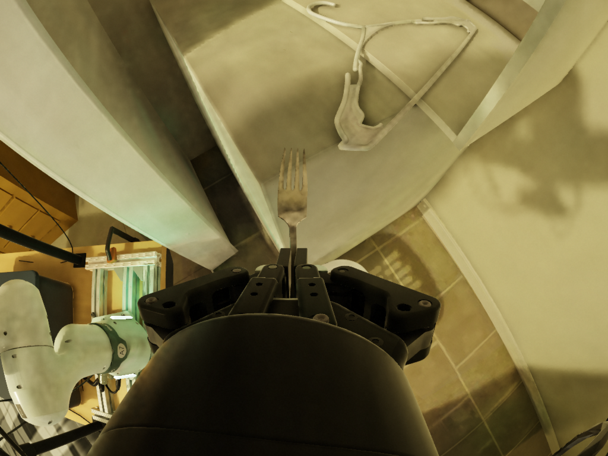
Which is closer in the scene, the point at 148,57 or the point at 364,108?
the point at 364,108

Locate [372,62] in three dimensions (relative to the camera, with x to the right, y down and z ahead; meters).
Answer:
(0.091, -0.219, 0.311)

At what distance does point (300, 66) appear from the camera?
0.315 meters

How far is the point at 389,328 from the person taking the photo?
0.315 feet

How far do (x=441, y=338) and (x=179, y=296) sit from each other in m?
1.105

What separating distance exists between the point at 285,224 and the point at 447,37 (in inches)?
15.85

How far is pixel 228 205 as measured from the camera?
113.8 cm

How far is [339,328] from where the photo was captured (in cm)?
5.3

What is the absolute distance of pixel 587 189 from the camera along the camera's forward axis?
37.9 cm

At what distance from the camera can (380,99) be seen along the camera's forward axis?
0.294 m

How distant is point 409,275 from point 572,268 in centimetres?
62.4

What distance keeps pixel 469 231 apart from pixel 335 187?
0.753 metres

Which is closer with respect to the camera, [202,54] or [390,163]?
[202,54]

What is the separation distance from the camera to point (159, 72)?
0.739m

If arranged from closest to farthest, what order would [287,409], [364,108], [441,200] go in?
1. [287,409]
2. [364,108]
3. [441,200]

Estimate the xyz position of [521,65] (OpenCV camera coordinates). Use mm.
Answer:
(173, -130, 143)

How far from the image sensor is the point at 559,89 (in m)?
0.343
